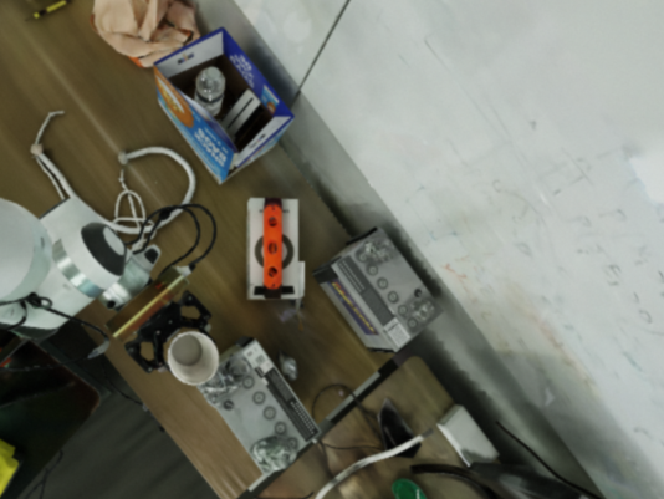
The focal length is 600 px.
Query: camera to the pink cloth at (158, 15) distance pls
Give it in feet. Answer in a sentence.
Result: The pink cloth at (158, 15) sits 4.3 ft from the camera.
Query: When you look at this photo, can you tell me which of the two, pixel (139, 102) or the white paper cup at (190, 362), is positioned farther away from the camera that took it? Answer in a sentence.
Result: Seen from the camera, of pixel (139, 102) and the white paper cup at (190, 362) the further one is pixel (139, 102).
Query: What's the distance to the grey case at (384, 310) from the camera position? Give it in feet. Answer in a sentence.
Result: The distance between the lens and the grey case at (384, 310) is 4.1 ft.
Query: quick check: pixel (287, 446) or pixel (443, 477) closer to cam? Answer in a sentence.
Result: Pixel (287, 446) and pixel (443, 477) differ in depth, and the closer of them is pixel (287, 446).
